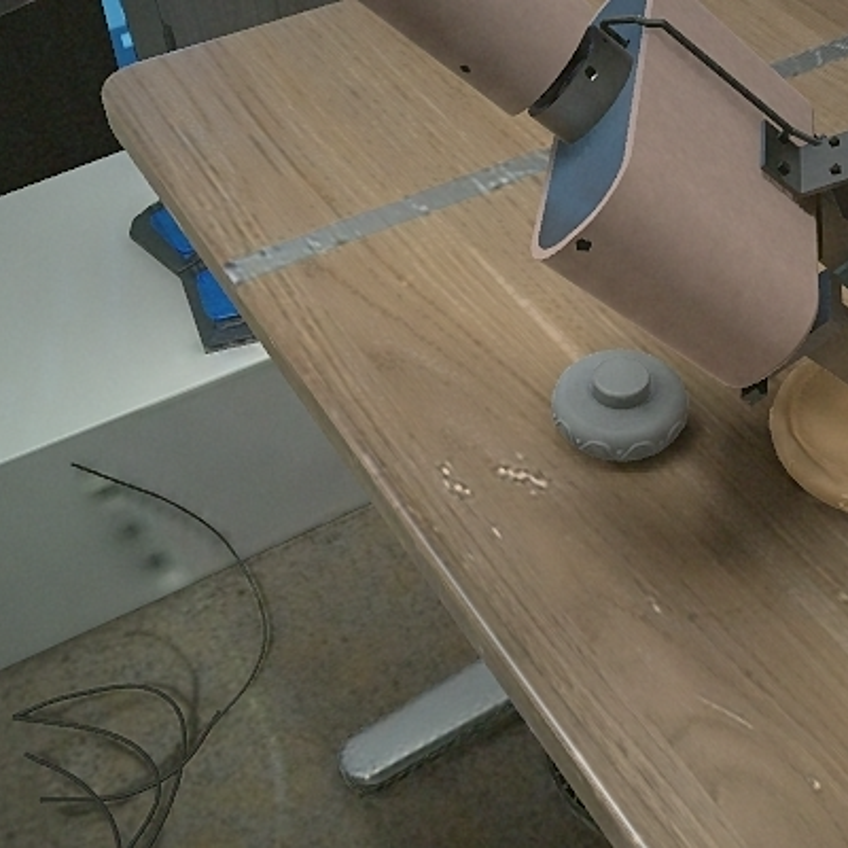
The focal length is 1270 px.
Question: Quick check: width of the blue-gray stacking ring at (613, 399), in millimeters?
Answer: 59mm

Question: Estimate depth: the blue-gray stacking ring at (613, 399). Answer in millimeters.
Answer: 535mm

